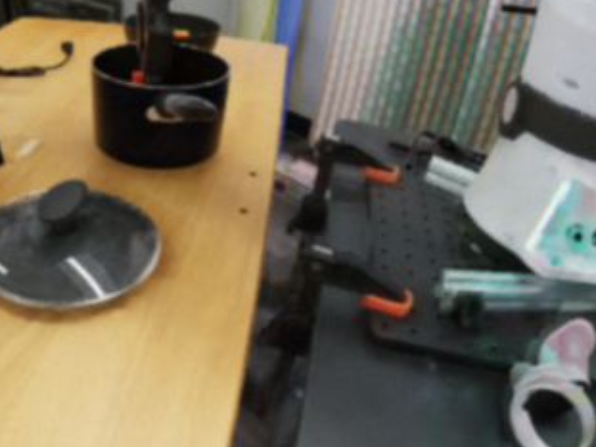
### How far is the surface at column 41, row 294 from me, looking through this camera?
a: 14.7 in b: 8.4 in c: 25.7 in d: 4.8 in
a

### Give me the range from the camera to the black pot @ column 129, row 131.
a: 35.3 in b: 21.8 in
b

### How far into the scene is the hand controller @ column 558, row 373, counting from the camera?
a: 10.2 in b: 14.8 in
b

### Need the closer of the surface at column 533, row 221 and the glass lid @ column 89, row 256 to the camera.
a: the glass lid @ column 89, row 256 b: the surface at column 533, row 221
a

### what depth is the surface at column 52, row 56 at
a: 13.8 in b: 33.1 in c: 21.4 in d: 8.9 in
b

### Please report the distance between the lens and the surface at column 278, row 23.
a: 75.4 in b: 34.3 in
a

